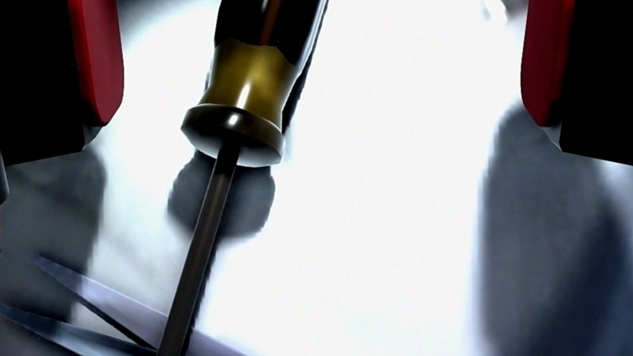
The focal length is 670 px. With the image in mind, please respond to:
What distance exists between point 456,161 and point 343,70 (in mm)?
42

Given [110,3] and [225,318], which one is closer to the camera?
[110,3]

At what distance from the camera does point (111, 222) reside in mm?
183

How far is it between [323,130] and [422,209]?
0.117ft

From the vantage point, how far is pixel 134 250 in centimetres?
18.1

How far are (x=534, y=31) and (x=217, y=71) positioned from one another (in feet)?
0.250

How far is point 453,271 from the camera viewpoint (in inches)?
7.07

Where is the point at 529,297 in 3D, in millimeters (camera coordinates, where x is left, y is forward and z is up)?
(-56, 178, -32)

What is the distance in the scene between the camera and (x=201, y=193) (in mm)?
185

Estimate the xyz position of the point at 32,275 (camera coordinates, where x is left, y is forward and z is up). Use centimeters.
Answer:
(7.6, 17.9, -2.6)

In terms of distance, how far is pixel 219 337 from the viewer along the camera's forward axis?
17.5 cm

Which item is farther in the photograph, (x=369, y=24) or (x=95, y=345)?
(x=369, y=24)

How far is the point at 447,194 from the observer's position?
0.607 ft

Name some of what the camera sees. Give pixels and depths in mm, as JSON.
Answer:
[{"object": "long screwdriver", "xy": [288, 21], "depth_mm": 170}]

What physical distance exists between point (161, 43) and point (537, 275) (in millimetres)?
124

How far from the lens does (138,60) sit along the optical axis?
19.5 centimetres

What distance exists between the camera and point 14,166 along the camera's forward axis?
7.36 inches

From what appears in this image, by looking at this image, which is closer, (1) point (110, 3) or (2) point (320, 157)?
(1) point (110, 3)
